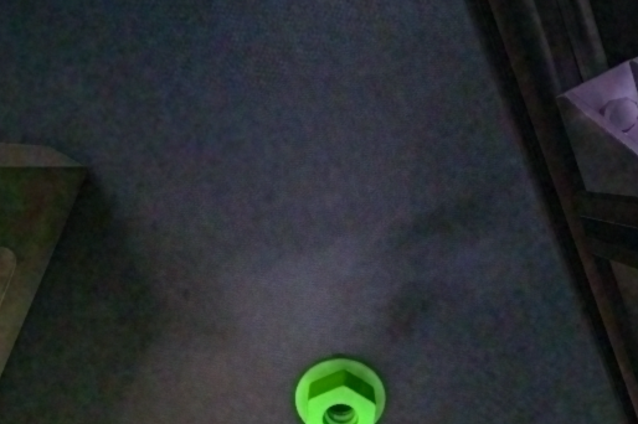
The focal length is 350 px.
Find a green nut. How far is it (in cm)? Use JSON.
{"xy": [361, 379], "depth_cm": 13.1}
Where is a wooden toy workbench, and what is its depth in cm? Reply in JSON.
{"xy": [21, 212], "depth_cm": 9.8}
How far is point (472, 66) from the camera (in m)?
0.108
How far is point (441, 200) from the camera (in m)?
0.118
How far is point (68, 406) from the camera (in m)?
0.136
